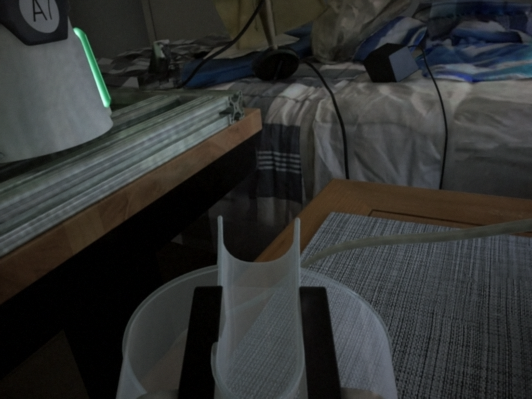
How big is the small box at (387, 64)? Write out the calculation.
True span ≈ 10.3 cm
Edge pixels: (368, 75), (410, 52)
Apparent span = sqrt((410 - 368)^2 + (75 - 52)^2) = 48 px
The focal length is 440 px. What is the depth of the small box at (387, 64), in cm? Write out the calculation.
Distance from the camera = focal length * true span / apparent span = 440 * 10.3 / 48 = 94.4 cm
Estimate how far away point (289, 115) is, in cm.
91.0
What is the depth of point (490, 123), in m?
0.72
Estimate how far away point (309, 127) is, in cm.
89.8
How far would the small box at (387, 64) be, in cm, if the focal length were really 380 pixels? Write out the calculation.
Distance from the camera = focal length * true span / apparent span = 380 * 10.3 / 48 = 81.5 cm
